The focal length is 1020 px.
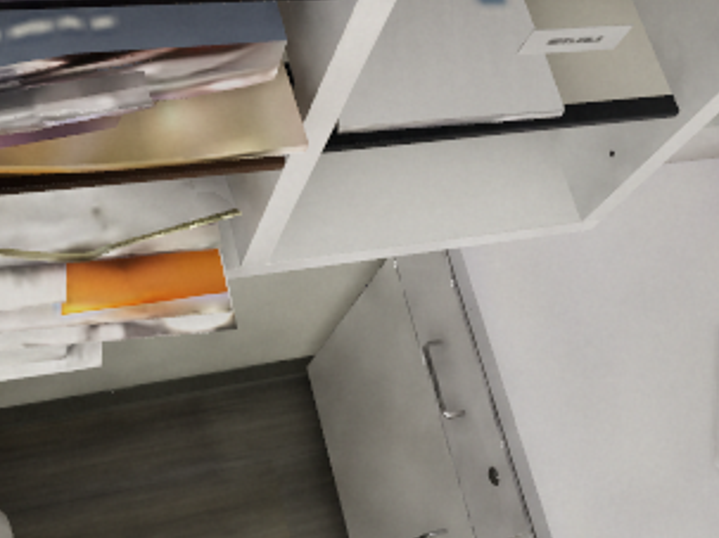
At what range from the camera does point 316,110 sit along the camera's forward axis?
0.471m

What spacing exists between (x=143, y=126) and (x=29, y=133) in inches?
1.93

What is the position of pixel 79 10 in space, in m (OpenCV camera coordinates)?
(-0.113, -0.105, 0.411)

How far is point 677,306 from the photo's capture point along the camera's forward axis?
137.7 centimetres

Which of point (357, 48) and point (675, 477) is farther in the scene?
point (675, 477)

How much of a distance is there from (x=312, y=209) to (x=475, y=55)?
15.8 centimetres

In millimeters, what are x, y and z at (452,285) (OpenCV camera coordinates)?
(122, 22, 1351)

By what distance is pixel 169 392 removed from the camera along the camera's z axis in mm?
1993

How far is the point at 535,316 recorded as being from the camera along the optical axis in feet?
4.294

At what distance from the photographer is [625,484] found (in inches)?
49.18

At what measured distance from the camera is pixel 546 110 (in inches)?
22.13

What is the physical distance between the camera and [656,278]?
1.386 meters

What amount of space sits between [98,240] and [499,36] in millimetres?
249

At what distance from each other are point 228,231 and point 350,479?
1286 mm

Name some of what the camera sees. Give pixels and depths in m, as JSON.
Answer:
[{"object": "envelope", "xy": [212, 138], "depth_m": 0.444}]

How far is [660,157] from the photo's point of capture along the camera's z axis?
63.9 centimetres
